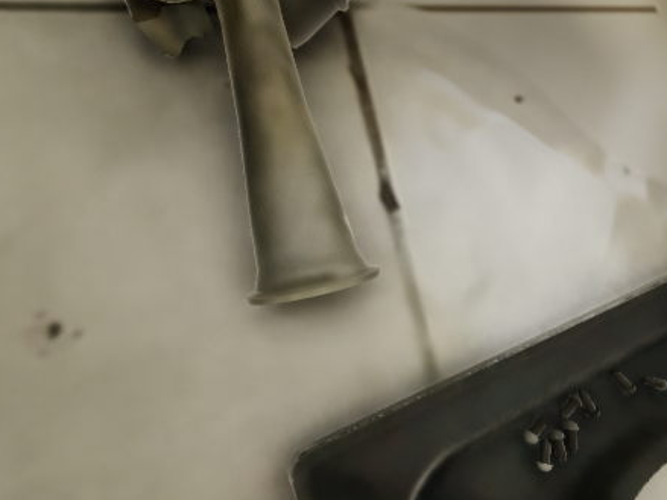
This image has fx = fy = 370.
[request] Estimate depth: the spot at pixel column 265, row 73. [metres]
[reply] ~0.091 meters
[request] If I'm looking through this camera, how far away is the spot at pixel column 313, row 190? [metres]
[reply] ~0.088 meters
[request] Is the spot at pixel column 309, row 142 or the spot at pixel column 532, row 354 the nearer one?
[reply] the spot at pixel column 309, row 142
[request] The spot at pixel column 456, row 467 and the spot at pixel column 328, row 485: which of them is farther from the lens?
[reply] the spot at pixel column 456, row 467
[request] Please tell me the depth of the spot at pixel column 424, row 490 as seen from the camera. [metres]
[reply] ~0.106 meters
